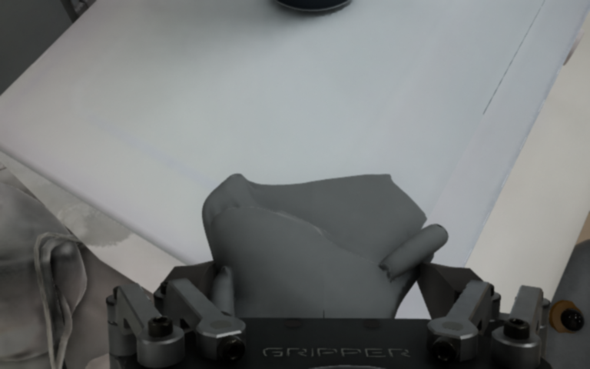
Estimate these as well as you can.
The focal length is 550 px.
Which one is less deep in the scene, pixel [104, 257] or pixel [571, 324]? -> Pixel [104, 257] is closer.
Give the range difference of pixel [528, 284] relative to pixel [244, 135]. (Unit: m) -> 0.226 m farther.
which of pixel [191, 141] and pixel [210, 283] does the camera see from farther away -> That would be pixel [191, 141].
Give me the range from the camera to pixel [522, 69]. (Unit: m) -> Pixel [522, 69] sits about 0.360 m away.
